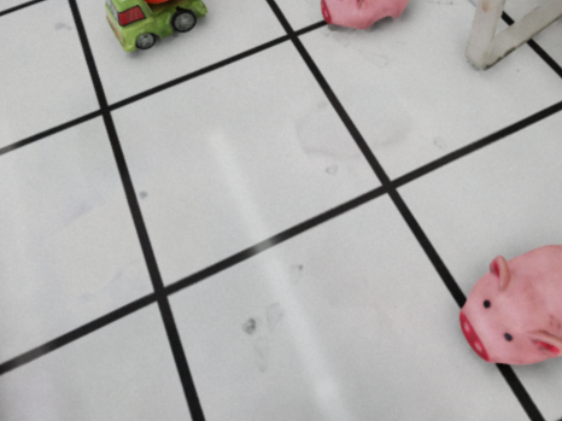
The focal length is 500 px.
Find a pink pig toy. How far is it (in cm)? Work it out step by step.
Pixel: (556, 288)
Endpoints: (535, 248), (535, 362)
Size in pixels = 362 − 248 = 114 px
Real size ≈ 3.5 cm
Depth = focal length × real size / size in pixels = 500 × 3.5 / 114 = 15.4 cm
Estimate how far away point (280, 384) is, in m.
0.172
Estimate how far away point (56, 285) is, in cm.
19.7
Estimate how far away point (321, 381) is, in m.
0.171
